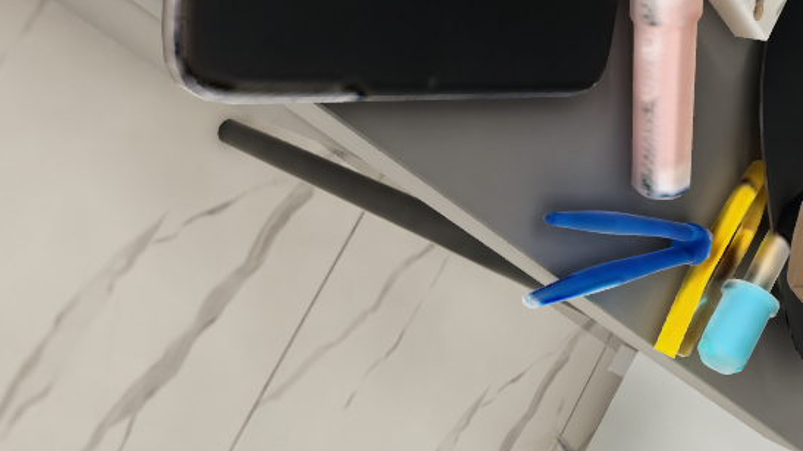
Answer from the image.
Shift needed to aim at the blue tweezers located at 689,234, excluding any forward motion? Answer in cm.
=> 14.0 centimetres right, then 15.0 centimetres down
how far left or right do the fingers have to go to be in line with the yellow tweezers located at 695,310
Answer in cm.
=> 15.8 centimetres right
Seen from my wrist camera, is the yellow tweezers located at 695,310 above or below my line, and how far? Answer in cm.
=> 20.1 centimetres down
